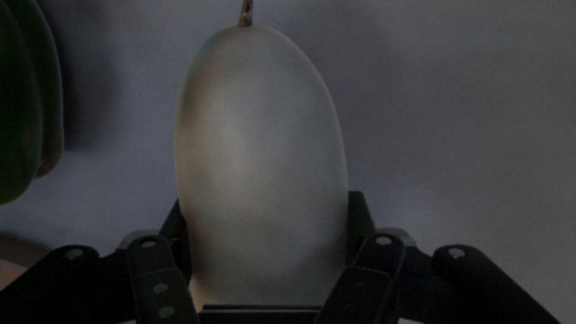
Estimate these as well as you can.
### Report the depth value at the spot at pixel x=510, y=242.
About 0.270 m

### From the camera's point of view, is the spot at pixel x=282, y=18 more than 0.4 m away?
No

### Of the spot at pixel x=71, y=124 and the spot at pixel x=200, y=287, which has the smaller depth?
The spot at pixel x=200, y=287

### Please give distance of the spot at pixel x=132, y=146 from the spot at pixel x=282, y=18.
About 0.095 m

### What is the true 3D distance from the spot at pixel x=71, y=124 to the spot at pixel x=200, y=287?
About 0.116 m

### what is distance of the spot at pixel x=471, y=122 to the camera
About 0.233 m

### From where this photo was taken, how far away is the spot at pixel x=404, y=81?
About 0.223 m

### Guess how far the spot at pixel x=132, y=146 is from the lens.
About 0.238 m

